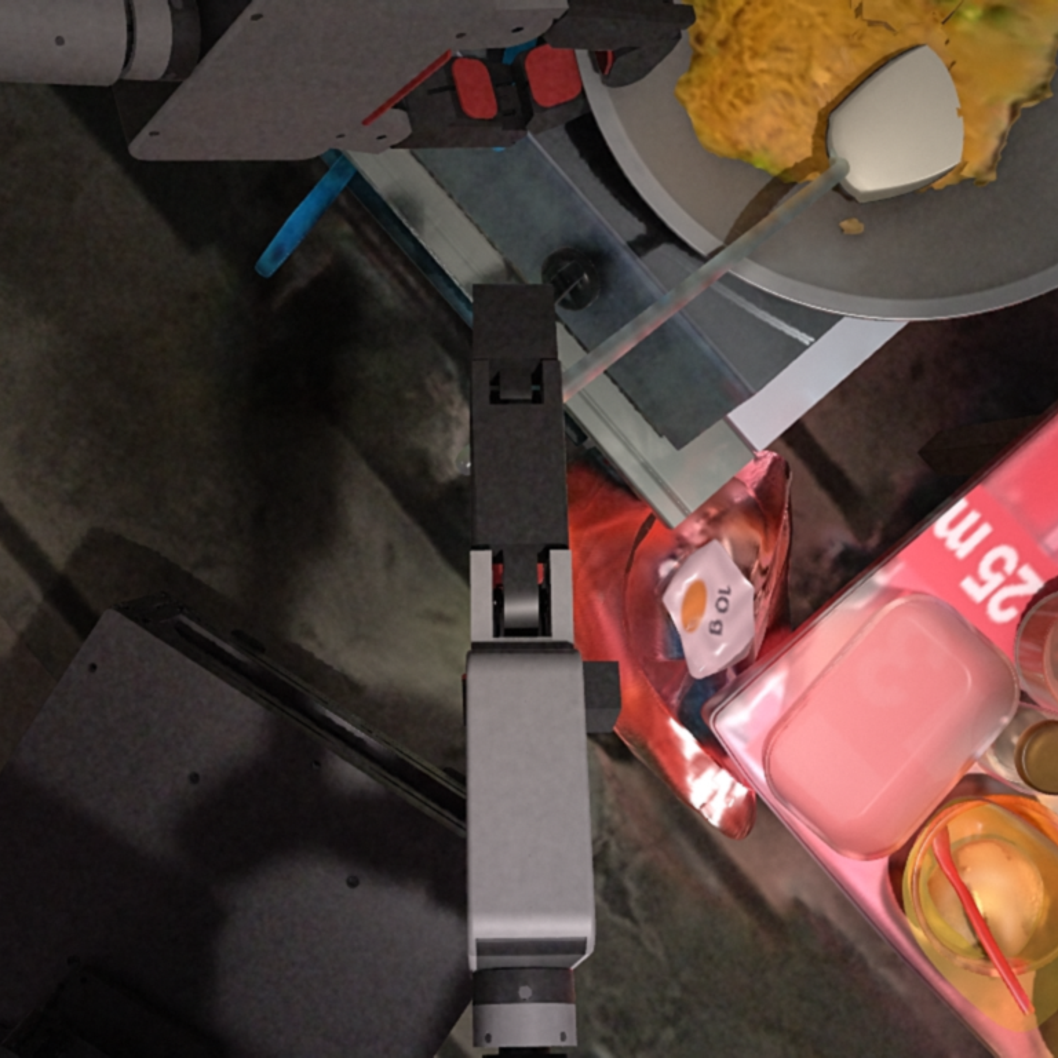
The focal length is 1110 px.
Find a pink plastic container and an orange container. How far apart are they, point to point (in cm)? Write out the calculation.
Pink plastic container: at (896, 686), depth ≈ 84.4 cm
Orange container: at (1022, 891), depth ≈ 81.3 cm
Difference across the image ≈ 16.7 cm
Depth difference = 84.4 − 81.3 = 3.1 cm
Total distance = √(difference across the image² + depth difference²) = √(16.7² + 3.1²) = 17.0 cm
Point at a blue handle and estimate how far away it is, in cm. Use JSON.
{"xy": [280, 252], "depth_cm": 102.5}
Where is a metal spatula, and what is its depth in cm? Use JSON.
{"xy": [894, 132], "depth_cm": 66.5}
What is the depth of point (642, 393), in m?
0.802
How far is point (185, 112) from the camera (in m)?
0.512
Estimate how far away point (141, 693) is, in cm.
109.1
